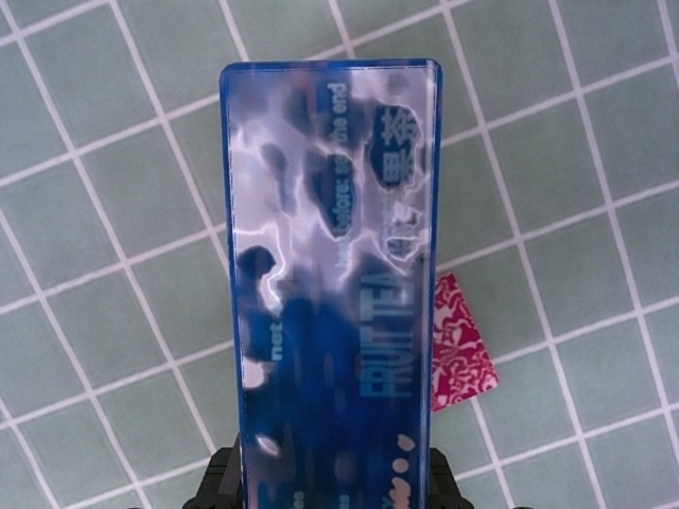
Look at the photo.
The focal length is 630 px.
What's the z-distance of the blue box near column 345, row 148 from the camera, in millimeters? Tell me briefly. Approximately 142mm.
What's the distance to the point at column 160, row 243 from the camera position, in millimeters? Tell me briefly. 257mm from the camera.
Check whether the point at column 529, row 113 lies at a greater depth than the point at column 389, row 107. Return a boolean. True
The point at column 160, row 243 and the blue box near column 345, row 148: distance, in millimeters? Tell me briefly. Around 138mm.
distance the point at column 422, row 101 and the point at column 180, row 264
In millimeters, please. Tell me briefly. Best guess: 152mm.
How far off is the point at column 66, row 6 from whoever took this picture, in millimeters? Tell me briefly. 236mm, roughly.
